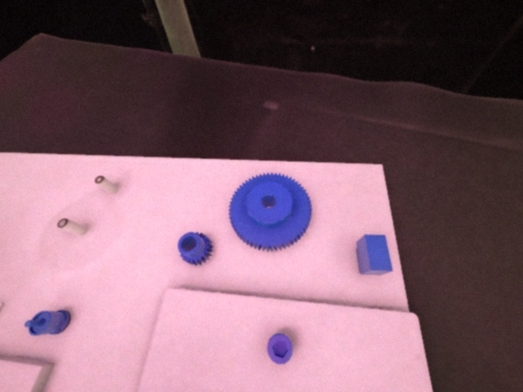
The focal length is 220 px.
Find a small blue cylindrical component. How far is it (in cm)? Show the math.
Location: (204, 246)
Endpoints: (178, 249), (212, 249)
Apparent size = 212 - 178 = 34 px
Real size ≈ 2.3 cm
Depth = focal length * real size / apparent size = 220 * 2.3 / 34 = 14.9 cm
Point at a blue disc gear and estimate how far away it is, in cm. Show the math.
Location: (247, 204)
Endpoints: (229, 201), (309, 221)
Apparent size = sqrt((309 - 229)^2 + (221 - 201)^2) = 82 px
Real size ≈ 6.1 cm
Depth = focal length * real size / apparent size = 220 * 6.1 / 82 = 16.4 cm
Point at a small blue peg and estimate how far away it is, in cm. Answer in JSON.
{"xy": [275, 350], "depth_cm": 11.2}
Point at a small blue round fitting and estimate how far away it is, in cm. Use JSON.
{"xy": [44, 324], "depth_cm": 13.6}
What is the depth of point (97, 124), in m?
0.248
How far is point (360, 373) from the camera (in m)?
0.114
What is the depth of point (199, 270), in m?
0.157
